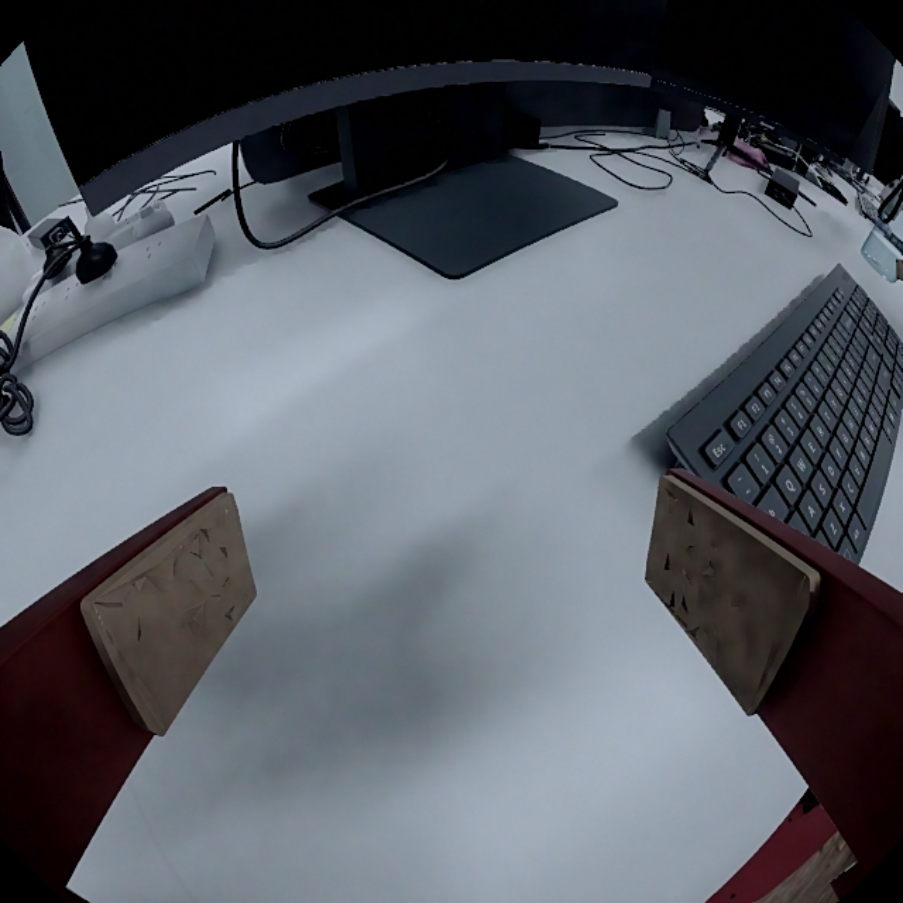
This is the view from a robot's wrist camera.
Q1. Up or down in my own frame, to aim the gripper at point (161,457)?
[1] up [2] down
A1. 2

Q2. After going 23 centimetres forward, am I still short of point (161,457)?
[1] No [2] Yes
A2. 1

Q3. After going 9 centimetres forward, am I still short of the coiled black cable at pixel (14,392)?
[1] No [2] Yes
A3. 2

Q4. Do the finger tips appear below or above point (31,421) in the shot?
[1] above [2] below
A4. 2

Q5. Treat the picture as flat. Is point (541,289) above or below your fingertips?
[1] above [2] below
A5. 1

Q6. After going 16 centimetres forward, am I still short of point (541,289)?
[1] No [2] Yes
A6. 2

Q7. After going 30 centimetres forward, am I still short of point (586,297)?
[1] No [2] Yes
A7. 1

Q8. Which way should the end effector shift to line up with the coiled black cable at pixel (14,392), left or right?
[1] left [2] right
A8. 1

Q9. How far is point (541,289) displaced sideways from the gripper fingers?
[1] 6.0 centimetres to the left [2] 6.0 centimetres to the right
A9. 2

